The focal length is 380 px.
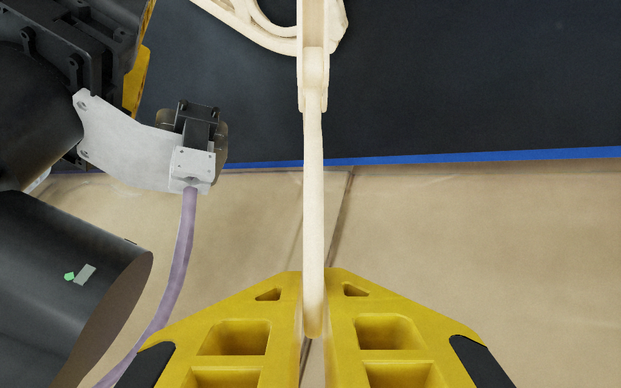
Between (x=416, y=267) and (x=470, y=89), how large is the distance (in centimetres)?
14.9

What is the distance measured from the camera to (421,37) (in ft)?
0.93

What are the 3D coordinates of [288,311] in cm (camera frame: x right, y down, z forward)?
(-0.4, 2.3, 7.4)

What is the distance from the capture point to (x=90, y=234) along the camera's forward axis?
0.15 metres

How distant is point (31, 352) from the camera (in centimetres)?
12.5

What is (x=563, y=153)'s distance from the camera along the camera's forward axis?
12.44 inches

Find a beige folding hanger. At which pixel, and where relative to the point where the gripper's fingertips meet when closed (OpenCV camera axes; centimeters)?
[318,29], offset (0.2, -7.3, 1.8)

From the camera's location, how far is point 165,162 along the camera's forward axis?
0.21 m

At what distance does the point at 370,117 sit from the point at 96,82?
22.9cm

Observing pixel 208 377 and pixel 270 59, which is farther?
pixel 270 59

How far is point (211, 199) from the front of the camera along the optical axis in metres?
0.44

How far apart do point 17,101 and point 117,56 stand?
4.7cm

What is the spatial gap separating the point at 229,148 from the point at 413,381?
39.9 cm

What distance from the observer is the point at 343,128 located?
0.37 metres

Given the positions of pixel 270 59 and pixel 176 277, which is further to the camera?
pixel 270 59

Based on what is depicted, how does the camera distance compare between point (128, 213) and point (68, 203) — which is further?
point (68, 203)

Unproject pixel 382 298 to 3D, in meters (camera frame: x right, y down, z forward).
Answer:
(0.015, 0.021, 0.077)

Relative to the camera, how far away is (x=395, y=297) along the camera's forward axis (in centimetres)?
7.8
